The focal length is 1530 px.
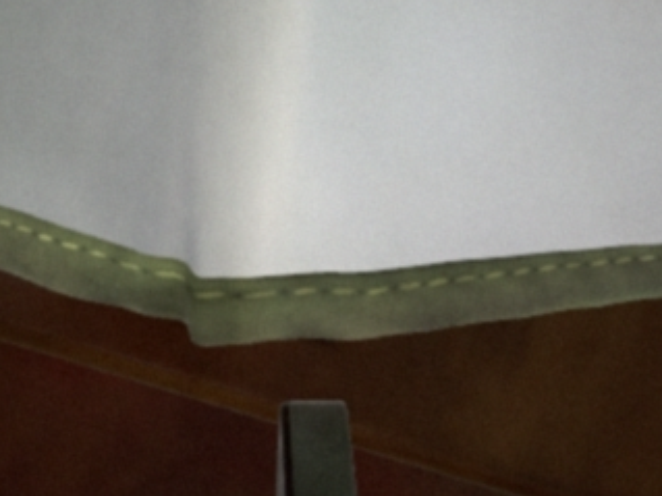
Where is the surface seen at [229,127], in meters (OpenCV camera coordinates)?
(-0.015, -0.018, 0.232)

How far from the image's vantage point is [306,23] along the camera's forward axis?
23.3cm

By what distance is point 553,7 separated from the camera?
11.01 inches

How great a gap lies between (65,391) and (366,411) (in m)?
0.339

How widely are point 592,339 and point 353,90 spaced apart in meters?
0.208

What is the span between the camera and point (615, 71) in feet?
0.969

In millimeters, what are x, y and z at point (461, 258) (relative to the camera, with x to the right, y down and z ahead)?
(22, 2, 264)

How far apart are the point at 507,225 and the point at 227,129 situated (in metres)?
0.063

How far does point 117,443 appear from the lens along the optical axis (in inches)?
29.27

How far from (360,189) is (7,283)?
0.193 metres

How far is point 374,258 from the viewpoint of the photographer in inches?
9.81

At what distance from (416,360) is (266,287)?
0.198 meters

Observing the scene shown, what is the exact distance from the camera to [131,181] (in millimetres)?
242

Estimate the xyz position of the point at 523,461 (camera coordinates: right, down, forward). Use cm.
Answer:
(5.4, 6.0, 43.6)

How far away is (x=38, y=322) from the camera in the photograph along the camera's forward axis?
417 mm

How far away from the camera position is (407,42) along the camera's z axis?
0.828ft

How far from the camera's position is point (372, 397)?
1.408 ft

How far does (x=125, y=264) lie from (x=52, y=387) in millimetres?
508
